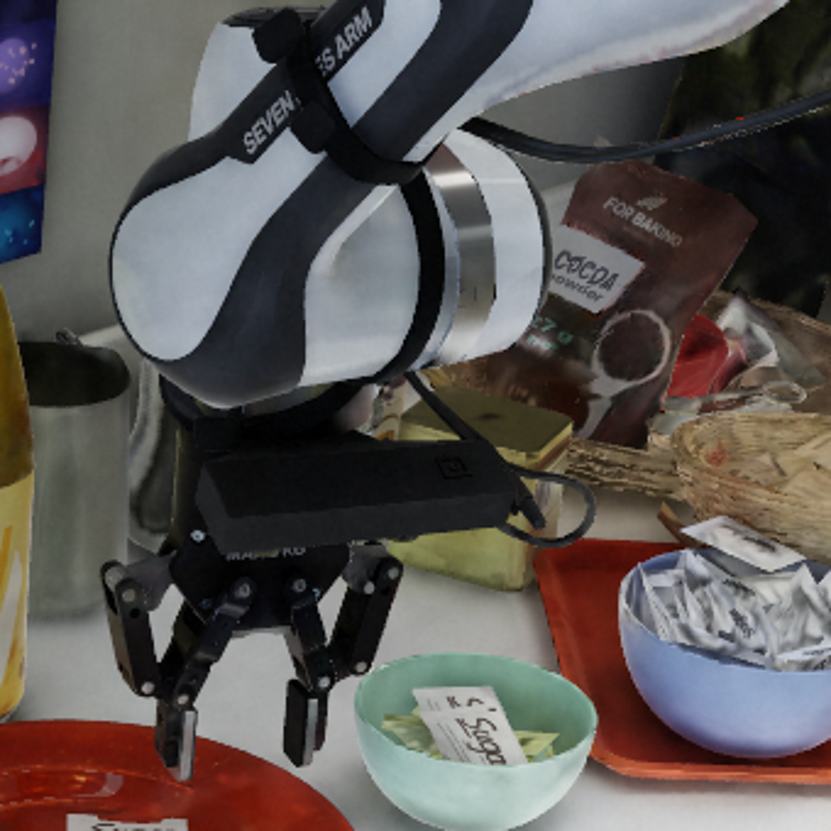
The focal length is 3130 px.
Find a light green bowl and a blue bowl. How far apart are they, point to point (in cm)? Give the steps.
Light green bowl: pixel (565, 717), depth ≈ 158.7 cm
Blue bowl: pixel (734, 670), depth ≈ 158.8 cm
Gap in the image plane ≈ 8.8 cm
Depth gap = 158.8 - 158.7 = 0.1 cm
Straight-line distance = √(gap in the image plane² + depth gap²) = √(8.8² + 0.1²) = 8.8 cm
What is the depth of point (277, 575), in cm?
139.8
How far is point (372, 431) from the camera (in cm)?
180.7
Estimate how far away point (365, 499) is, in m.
1.305
